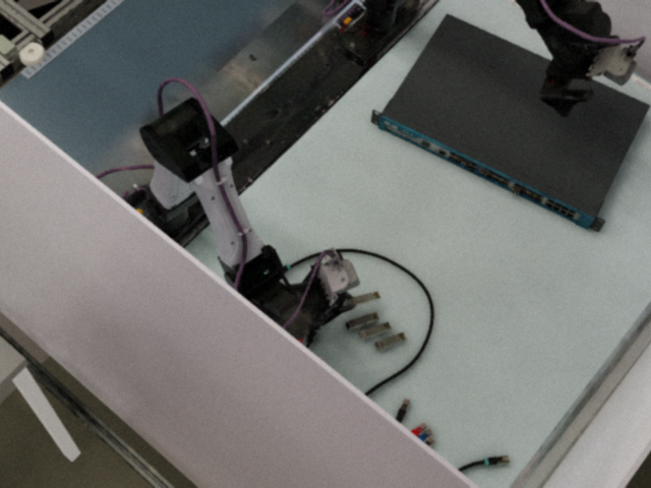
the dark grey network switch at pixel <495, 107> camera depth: 1.93 m.
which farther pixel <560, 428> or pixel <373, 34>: Pixel <373, 34>.
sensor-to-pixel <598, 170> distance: 1.88 m.
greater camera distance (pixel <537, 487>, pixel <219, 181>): Pixel <537, 487>.
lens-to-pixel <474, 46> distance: 2.00 m.
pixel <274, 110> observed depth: 1.96 m.
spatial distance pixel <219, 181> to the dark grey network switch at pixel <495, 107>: 0.72 m.
